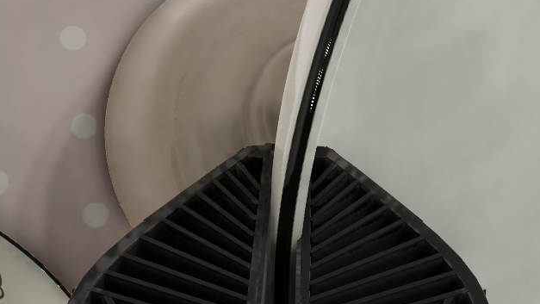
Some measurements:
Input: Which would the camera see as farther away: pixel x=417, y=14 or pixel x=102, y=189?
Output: pixel x=102, y=189
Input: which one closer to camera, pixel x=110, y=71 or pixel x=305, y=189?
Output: pixel x=305, y=189
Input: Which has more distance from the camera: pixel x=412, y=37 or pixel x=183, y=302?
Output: pixel x=412, y=37
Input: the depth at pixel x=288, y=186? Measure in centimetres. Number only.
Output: 12.3
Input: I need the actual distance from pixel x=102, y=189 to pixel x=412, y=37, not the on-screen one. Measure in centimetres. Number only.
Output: 17.6
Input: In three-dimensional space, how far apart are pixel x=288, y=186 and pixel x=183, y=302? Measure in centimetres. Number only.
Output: 2.0
